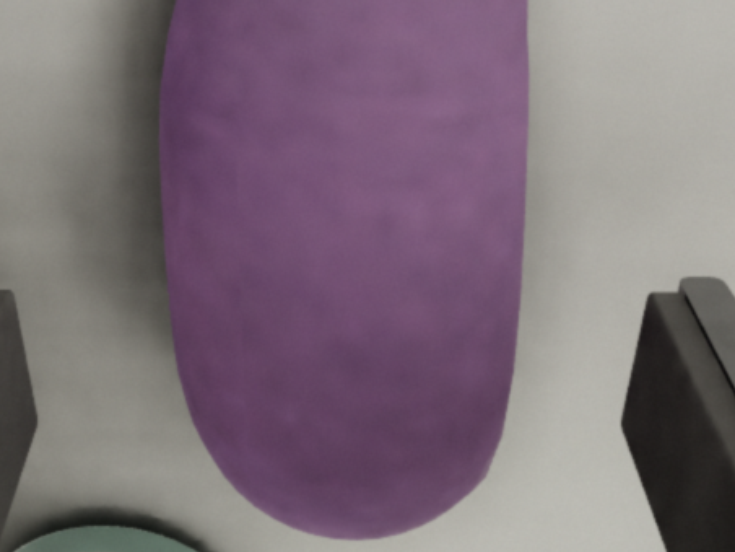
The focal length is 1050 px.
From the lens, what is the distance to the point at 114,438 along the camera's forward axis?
15.7 cm

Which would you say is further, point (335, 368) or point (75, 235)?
point (75, 235)

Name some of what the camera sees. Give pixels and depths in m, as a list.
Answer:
- purple toy eggplant (345,316): 0.095 m

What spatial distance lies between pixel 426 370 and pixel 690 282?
0.091 feet

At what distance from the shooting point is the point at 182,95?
0.10 m

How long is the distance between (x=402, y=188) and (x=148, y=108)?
49mm

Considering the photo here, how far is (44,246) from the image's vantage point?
0.453 ft

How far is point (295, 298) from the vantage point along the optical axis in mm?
95

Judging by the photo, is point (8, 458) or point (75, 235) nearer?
point (8, 458)

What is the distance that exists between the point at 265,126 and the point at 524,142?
0.02 metres

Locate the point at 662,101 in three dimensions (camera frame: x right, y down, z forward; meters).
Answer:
(0.036, -0.021, 0.130)

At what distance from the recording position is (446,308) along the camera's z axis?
0.315ft

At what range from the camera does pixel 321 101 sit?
8.9 centimetres

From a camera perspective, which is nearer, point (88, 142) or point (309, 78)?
point (309, 78)

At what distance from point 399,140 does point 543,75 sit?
0.144 feet

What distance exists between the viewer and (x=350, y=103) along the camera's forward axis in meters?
0.09

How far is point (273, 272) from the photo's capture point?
0.09 m

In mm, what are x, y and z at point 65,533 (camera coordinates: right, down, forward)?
(-47, 40, 161)
